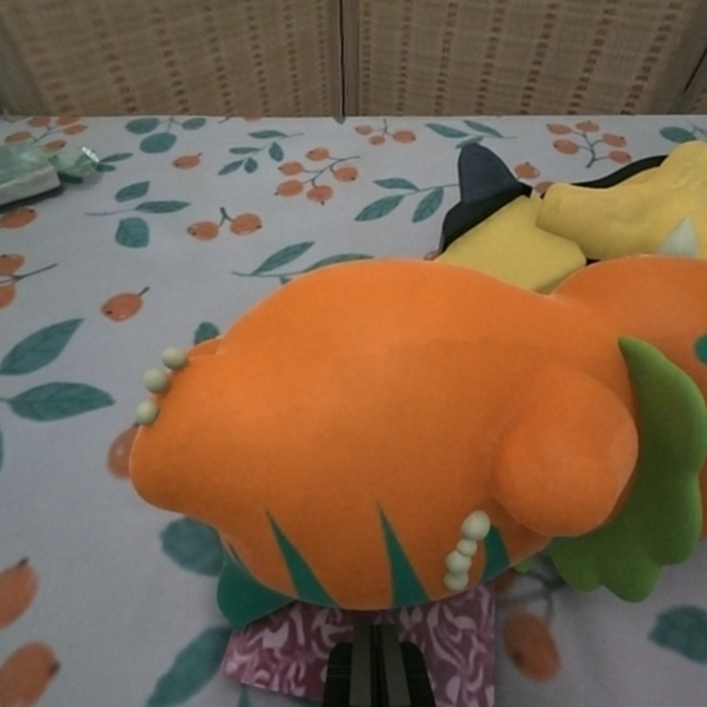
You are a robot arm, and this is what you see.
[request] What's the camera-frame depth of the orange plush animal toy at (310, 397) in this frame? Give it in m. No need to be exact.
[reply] 0.09
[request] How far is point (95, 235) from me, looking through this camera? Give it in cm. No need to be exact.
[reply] 29
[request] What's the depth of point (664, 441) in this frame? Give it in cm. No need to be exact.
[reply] 10
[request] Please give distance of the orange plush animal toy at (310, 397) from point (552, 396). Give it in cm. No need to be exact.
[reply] 5
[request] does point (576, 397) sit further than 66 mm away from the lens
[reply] Yes
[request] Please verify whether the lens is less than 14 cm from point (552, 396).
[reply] Yes
